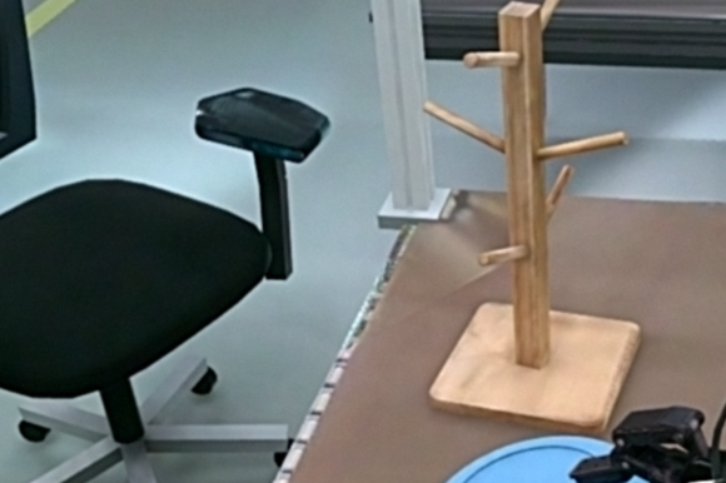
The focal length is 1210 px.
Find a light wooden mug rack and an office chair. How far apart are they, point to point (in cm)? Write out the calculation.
Light wooden mug rack: at (540, 347), depth ≈ 108.9 cm
Office chair: at (107, 282), depth ≈ 181.8 cm
Gap across the image ≈ 62.4 cm
Depth gap = 181.8 − 108.9 = 72.9 cm
Distance = √(gap across the image² + depth gap²) = √(62.4² + 72.9²) = 96.0 cm
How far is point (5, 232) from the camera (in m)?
1.96
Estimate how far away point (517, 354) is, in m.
1.10
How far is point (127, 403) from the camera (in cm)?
204.9
